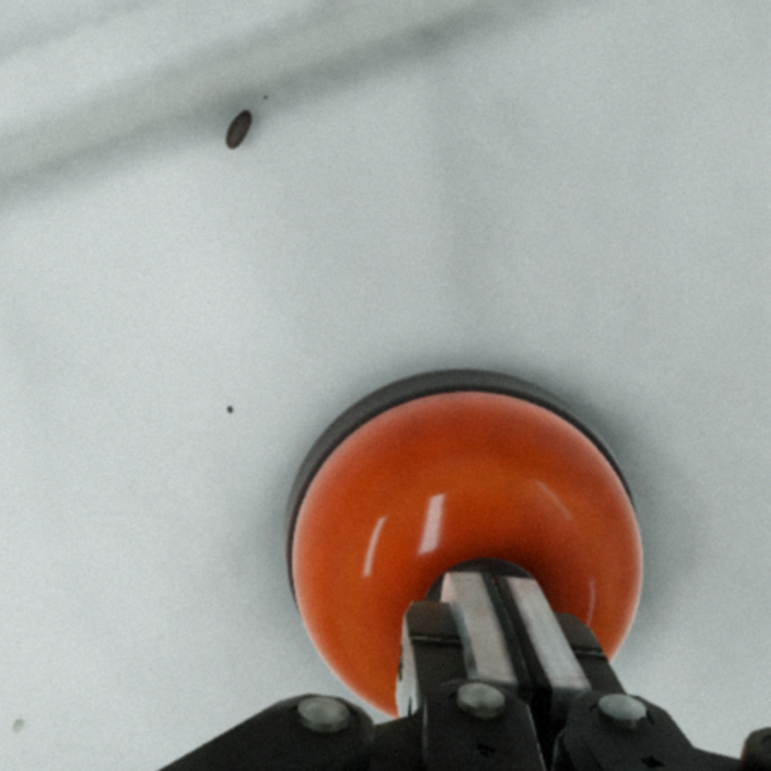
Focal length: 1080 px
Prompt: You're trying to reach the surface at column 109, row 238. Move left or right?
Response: left

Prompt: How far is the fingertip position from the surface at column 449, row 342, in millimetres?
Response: 68 mm

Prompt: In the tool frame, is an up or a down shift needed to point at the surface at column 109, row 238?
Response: up

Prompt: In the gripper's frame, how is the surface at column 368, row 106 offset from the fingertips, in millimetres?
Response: 16 mm left, then 79 mm up, then 59 mm forward

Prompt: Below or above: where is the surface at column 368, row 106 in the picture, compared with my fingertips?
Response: above

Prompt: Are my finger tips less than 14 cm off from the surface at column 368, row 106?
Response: yes

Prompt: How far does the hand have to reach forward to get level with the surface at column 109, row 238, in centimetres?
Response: 6 cm

